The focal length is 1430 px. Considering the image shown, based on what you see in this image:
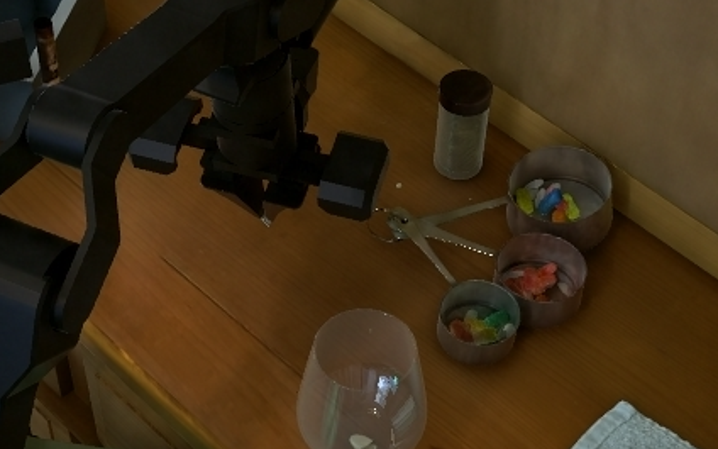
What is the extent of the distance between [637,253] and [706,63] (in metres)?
0.18

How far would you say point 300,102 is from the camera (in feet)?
3.37

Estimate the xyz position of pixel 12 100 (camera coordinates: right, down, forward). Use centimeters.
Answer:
(-28.4, -10.1, 117.5)

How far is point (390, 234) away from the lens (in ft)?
3.80

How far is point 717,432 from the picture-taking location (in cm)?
103.6

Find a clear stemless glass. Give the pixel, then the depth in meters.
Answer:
(370, 405), 0.926 meters

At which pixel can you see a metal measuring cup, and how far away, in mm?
(552,310), 1080 mm

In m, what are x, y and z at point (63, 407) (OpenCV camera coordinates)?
(-0.278, 0.172, 1.350)

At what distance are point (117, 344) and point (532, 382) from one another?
0.31 m

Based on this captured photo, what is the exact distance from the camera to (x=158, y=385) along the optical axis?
1051 millimetres

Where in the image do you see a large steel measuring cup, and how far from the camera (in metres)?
[557, 160], 1.178 metres

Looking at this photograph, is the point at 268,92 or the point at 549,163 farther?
the point at 549,163

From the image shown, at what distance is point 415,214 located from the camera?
3.848 feet

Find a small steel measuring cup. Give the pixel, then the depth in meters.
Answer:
(451, 302), 1.095 meters

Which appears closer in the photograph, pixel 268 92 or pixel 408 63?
pixel 268 92

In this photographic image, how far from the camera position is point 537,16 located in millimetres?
1143

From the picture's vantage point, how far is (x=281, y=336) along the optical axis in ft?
3.56

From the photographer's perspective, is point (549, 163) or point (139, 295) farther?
point (549, 163)

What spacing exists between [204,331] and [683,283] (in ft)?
1.25

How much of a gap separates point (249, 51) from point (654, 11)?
33.5cm

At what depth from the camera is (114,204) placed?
769mm

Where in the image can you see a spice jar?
[469,138]
